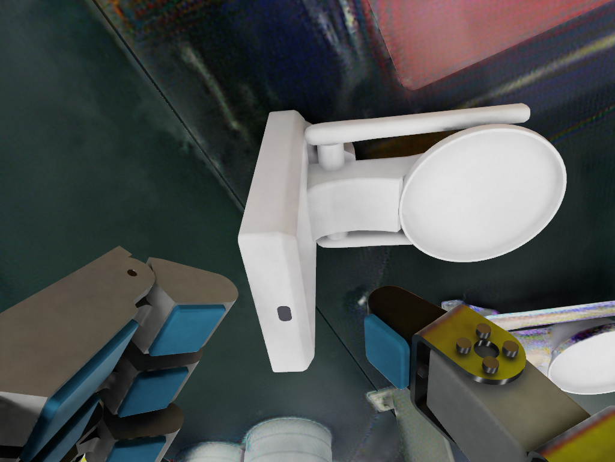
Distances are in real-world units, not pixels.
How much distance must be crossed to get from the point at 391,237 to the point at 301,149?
10.0 cm

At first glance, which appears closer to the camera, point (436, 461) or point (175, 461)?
point (436, 461)

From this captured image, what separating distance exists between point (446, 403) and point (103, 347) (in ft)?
0.306

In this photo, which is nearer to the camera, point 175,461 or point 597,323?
point 597,323

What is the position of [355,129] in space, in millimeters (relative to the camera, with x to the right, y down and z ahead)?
(29, -60, 242)

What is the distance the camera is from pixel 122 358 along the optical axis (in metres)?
0.137

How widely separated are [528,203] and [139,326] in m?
0.241

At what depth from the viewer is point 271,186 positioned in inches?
7.72

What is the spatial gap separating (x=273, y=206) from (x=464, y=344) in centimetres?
10.2

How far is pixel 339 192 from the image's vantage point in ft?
0.824

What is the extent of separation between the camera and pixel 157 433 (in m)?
0.154

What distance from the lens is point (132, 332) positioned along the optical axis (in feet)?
0.356

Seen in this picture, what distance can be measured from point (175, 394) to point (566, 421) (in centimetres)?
12.9

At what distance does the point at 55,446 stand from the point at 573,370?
43.1cm

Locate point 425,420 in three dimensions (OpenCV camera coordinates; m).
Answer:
(0.127, 0.203, 0.438)

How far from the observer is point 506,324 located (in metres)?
0.358

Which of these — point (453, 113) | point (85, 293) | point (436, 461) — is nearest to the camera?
point (85, 293)

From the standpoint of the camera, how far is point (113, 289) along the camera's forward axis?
11.2 cm

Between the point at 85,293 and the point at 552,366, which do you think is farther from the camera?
the point at 552,366

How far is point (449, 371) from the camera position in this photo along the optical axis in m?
0.109

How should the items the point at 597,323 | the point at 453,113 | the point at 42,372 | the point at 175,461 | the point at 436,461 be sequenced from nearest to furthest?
the point at 42,372 → the point at 453,113 → the point at 597,323 → the point at 436,461 → the point at 175,461

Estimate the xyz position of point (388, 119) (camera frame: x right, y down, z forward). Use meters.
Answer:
(0.049, -0.066, 0.243)

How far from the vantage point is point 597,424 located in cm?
8.6
